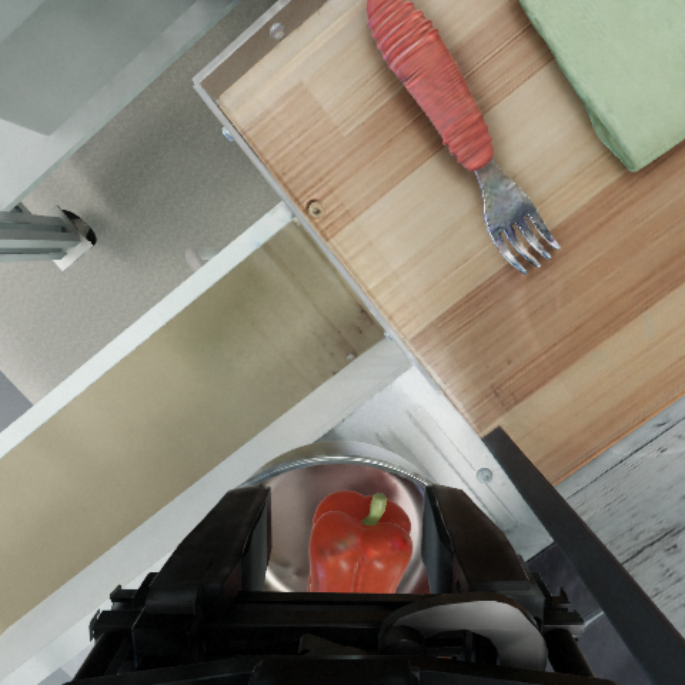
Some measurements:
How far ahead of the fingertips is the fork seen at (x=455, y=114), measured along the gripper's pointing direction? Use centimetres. 7.9 cm
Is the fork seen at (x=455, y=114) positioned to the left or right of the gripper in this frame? right
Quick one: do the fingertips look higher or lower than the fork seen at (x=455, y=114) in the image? lower
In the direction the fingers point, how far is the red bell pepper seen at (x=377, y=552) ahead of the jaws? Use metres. 0.033 m
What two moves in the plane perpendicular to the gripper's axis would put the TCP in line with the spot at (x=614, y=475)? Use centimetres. 12.4 cm to the right, 2.4 cm down
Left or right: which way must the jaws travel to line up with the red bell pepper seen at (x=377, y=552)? right
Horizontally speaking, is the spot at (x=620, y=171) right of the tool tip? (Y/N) Y
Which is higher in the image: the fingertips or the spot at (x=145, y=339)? the spot at (x=145, y=339)
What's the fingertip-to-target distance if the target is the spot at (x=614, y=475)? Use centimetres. 14.9 cm
